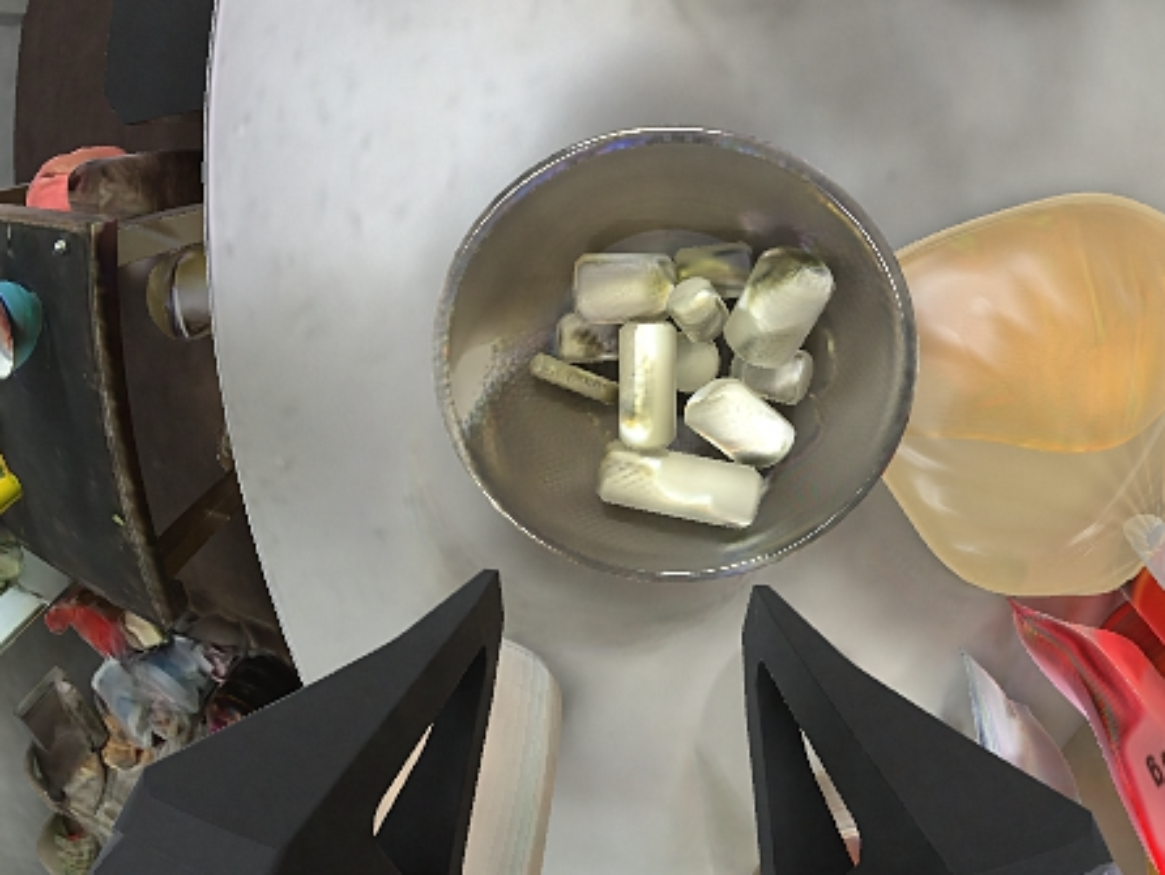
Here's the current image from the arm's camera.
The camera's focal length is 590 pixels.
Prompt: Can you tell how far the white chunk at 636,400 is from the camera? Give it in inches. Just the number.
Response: 7.4

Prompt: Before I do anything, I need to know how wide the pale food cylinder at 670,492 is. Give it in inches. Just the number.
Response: 0.8

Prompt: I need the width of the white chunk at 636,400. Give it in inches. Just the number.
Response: 0.7

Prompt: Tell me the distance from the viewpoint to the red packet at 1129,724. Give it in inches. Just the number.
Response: 6.2

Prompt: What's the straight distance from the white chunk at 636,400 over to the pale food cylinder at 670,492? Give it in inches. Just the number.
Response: 1.2

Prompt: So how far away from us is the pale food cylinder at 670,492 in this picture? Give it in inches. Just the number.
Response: 7.5

